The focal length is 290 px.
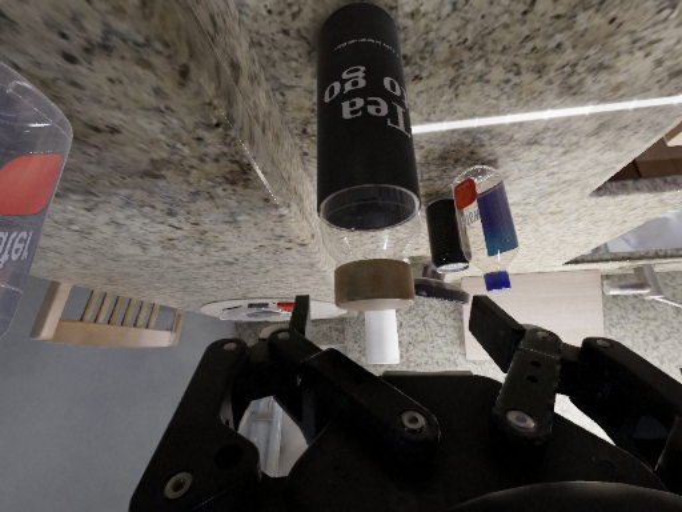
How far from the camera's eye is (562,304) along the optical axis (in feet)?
3.307

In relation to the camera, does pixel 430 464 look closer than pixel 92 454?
Yes

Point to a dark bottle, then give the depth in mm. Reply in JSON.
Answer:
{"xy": [366, 179], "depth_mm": 170}

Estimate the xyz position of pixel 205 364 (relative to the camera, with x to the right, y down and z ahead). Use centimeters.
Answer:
(-4.3, 3.4, 9.2)

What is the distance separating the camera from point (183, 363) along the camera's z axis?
3.928 ft

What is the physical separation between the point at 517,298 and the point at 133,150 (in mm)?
1142

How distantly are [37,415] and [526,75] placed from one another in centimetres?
189.6

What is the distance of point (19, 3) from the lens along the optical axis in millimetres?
121

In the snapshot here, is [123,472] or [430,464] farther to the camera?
[123,472]

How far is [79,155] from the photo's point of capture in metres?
0.211

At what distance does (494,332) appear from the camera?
0.133m

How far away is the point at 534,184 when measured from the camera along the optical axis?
482 mm

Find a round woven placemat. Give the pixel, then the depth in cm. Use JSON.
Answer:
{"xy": [269, 300], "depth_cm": 73.9}

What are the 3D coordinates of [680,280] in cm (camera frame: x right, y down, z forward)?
(122.3, 8.9, 105.1)

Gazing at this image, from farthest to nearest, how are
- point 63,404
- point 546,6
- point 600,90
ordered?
point 63,404 > point 600,90 > point 546,6

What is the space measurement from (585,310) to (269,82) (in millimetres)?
1209

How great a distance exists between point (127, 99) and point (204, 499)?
200 millimetres

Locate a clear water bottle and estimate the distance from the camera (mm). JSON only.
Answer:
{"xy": [497, 232], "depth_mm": 382}

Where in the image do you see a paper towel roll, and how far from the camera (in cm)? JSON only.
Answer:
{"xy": [376, 327], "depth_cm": 96.8}

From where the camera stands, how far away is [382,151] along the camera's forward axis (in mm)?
177

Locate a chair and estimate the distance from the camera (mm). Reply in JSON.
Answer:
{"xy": [47, 330], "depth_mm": 668}

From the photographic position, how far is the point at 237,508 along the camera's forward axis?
2.37 inches
